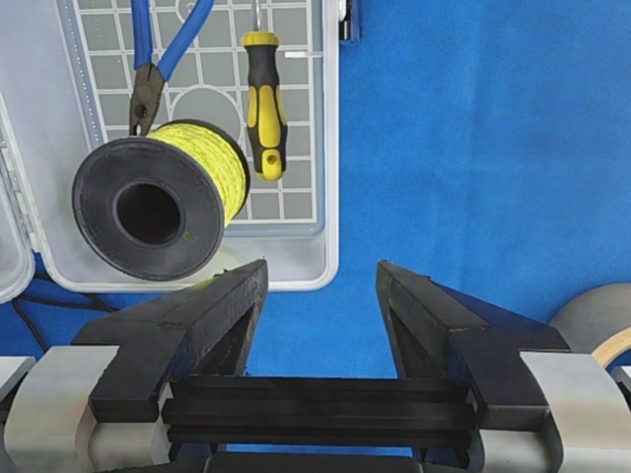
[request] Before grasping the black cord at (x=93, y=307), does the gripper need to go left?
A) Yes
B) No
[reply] A
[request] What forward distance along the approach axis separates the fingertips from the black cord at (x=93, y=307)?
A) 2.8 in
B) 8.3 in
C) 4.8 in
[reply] C
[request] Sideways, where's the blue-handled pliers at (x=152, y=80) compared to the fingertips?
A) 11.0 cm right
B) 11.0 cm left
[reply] B
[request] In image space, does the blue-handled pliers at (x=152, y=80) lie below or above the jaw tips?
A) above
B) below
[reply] A
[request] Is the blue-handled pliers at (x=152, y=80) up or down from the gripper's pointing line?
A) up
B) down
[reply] A
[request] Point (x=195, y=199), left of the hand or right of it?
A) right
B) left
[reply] B
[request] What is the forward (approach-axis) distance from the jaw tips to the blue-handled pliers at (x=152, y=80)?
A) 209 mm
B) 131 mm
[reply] B
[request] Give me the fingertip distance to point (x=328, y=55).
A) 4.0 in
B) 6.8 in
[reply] A
